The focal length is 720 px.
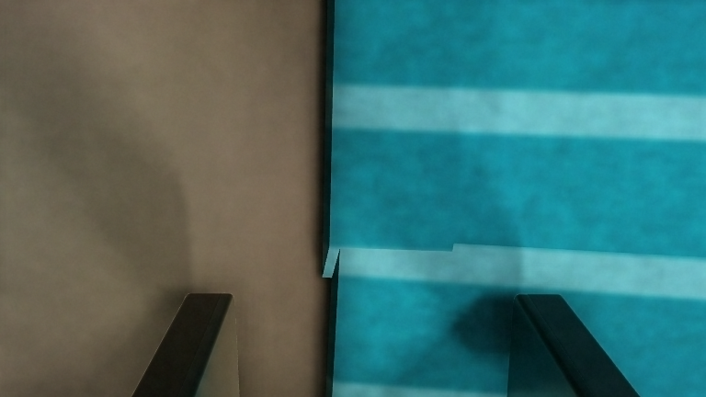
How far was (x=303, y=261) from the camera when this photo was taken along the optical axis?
0.394 feet

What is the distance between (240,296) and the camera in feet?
0.401

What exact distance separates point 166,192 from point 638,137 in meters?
0.075

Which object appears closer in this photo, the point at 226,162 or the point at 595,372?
the point at 595,372

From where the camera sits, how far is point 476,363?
0.118 meters

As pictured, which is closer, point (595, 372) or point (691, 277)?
point (595, 372)

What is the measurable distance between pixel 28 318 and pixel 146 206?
0.099ft

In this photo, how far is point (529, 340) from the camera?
9.8 centimetres

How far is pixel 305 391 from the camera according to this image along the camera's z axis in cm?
12.6

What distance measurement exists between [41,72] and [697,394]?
0.387 ft

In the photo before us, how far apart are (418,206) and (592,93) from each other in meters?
0.031

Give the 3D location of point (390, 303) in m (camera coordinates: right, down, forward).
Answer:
(0.006, 0.017, 0.116)

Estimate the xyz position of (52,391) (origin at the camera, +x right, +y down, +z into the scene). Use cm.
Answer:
(-5.4, 3.4, 12.8)

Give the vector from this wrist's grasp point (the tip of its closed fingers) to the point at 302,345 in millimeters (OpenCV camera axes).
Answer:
(-12, 1, 13)

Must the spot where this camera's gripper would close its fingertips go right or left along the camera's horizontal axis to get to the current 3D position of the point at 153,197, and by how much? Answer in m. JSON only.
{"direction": "left", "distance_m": 0.036}

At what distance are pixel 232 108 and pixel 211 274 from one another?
0.028 m

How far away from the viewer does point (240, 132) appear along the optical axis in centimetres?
11.5

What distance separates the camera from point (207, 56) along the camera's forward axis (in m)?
0.112

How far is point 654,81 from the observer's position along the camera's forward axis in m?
0.105

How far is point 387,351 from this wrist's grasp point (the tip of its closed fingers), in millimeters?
7

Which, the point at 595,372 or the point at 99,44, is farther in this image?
the point at 99,44

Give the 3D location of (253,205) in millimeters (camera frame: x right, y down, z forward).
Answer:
(-16, 1, 118)

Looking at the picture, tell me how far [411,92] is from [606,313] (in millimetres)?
47

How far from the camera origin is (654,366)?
0.382ft
